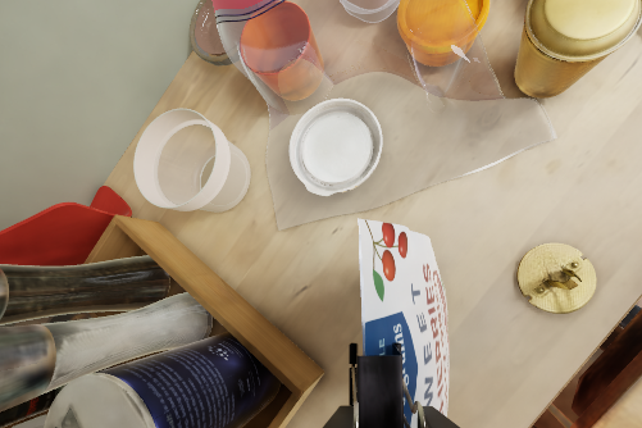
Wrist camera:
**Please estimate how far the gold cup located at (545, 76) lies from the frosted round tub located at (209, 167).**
About 13.4 inches

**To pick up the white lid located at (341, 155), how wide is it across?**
About 3.7 inches

